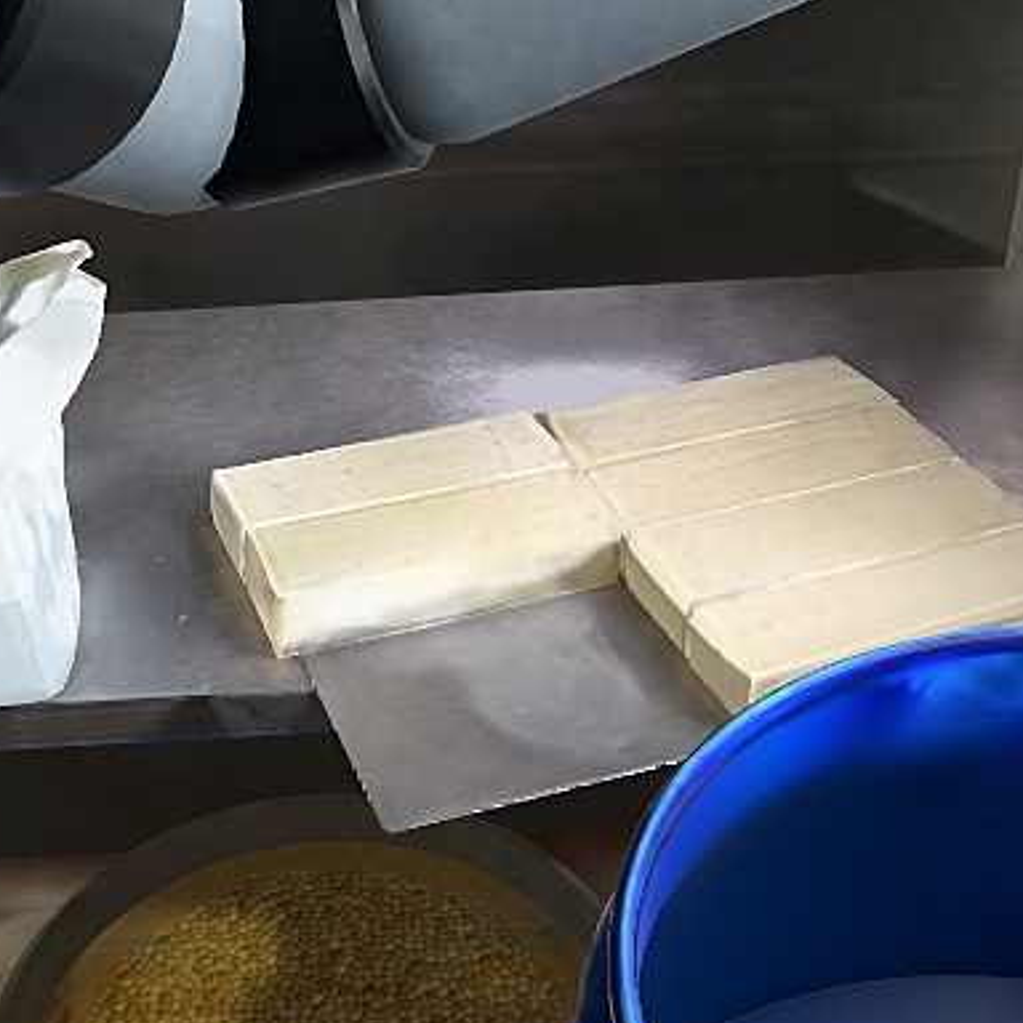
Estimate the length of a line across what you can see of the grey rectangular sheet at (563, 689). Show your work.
Physical size: about 20.7 cm
Opposite edges: (343, 746), (684, 658)
Apparent size = sqrt((684 - 343)^2 + (746 - 658)^2) = 352 px
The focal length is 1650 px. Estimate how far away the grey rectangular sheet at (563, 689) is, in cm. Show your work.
Distance from the camera = focal length * physical size / apparent size = 1650 * 20.7 / 352 = 97.0 cm
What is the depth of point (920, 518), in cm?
99.2
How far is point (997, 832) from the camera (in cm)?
90.7
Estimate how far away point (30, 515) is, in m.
0.897
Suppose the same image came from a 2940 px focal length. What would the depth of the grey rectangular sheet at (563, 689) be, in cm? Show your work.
Distance from the camera = focal length * physical size / apparent size = 2940 * 20.7 / 352 = 172.9 cm
